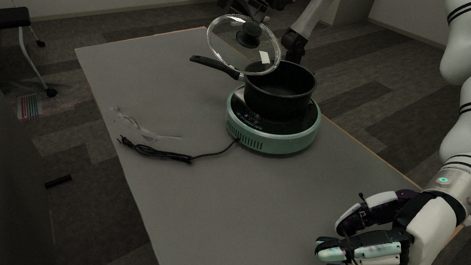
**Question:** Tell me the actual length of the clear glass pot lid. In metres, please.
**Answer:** 0.193

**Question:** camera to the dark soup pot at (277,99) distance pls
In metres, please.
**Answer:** 0.606

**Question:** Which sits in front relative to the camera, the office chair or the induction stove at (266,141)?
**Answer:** induction stove

